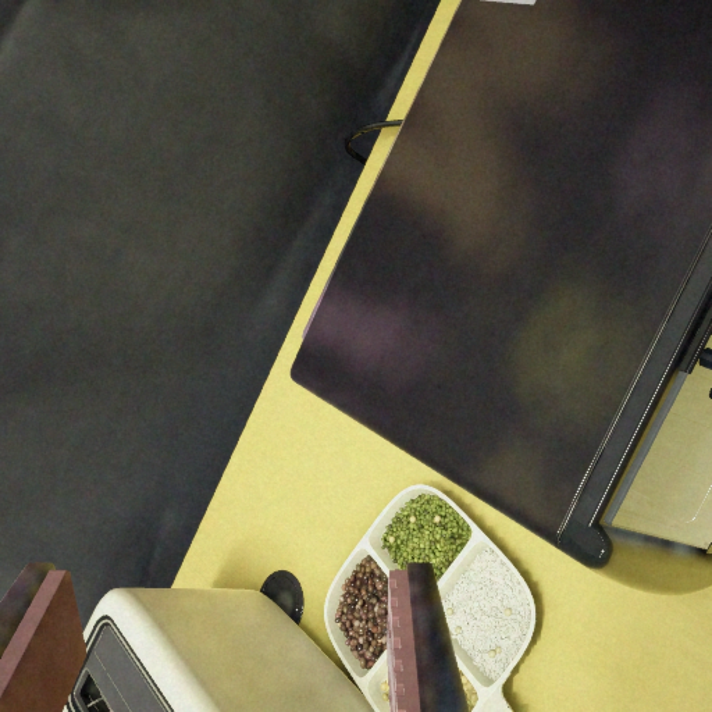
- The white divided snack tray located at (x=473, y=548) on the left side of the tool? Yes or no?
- No.
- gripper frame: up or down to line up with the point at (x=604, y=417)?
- Down.
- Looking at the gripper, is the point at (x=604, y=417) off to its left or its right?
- Right.
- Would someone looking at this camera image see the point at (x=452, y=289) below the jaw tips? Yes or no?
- No.
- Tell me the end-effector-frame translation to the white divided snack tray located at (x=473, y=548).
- 10.9 cm to the right, 27.2 cm down, 33.8 cm forward.
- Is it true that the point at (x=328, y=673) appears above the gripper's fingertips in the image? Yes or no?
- No.
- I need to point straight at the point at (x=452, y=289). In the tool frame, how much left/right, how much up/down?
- 7.2 cm to the right, 4.0 cm down.
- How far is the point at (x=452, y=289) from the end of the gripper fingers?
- ~27.9 cm.
